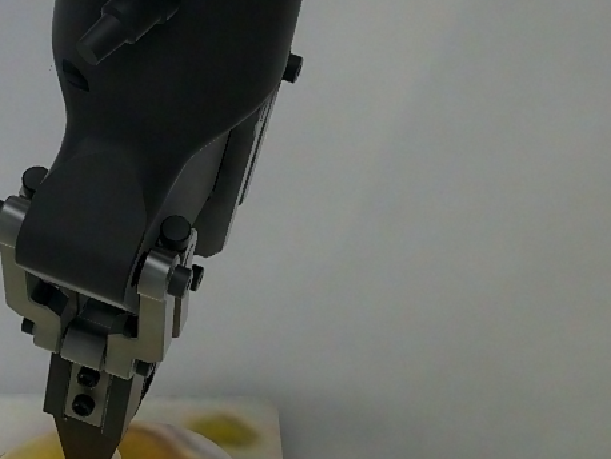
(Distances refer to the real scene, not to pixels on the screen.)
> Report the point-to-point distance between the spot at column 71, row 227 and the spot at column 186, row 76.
approx. 3.8 cm
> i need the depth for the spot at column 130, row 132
approx. 38.7 cm
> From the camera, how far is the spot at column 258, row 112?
approx. 43.6 cm
